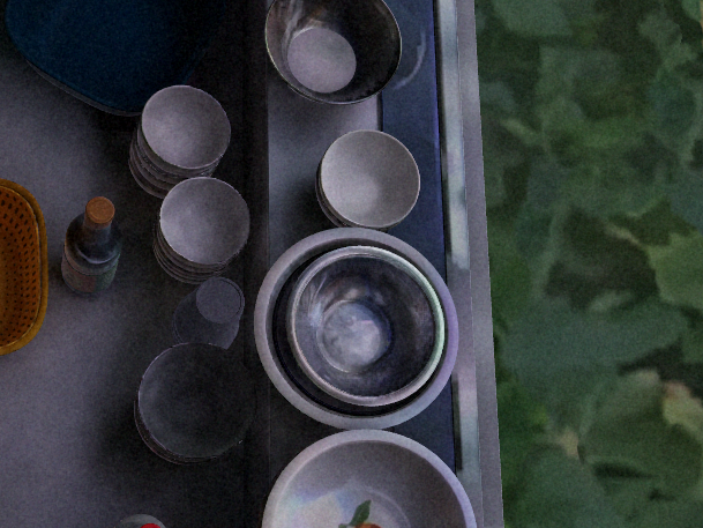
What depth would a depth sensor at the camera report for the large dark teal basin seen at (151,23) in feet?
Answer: 5.5 feet
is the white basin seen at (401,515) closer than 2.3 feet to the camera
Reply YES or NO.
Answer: NO
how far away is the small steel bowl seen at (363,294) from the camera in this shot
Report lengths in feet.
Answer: 4.6 feet
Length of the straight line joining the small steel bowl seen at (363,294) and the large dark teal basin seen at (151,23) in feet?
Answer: 1.7 feet
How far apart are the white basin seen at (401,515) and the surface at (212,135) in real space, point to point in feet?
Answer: 1.8 feet
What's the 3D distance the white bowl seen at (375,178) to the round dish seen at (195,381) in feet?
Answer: 1.1 feet
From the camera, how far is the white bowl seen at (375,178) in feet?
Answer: 4.8 feet
